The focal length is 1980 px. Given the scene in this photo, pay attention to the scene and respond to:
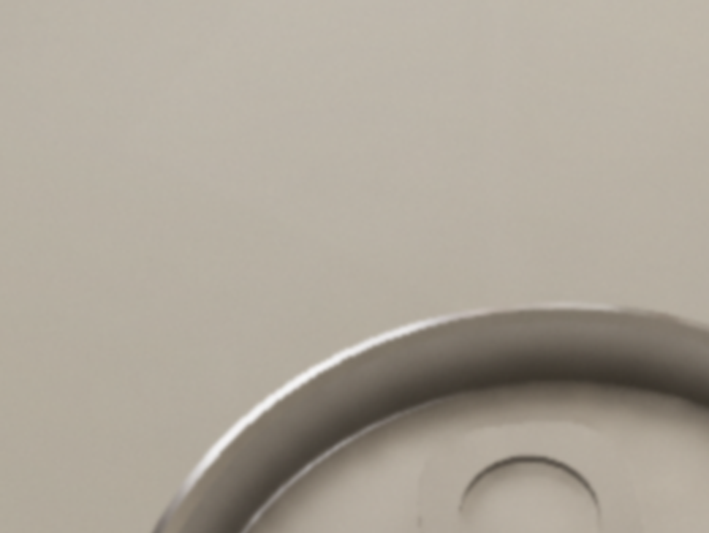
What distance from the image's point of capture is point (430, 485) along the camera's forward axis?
0.128 m

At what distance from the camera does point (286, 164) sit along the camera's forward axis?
33.4 centimetres

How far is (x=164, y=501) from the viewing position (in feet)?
0.985

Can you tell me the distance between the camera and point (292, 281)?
1.053ft

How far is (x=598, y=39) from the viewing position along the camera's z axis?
0.344 metres

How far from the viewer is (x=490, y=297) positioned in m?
0.316

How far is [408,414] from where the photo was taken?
5.20 inches
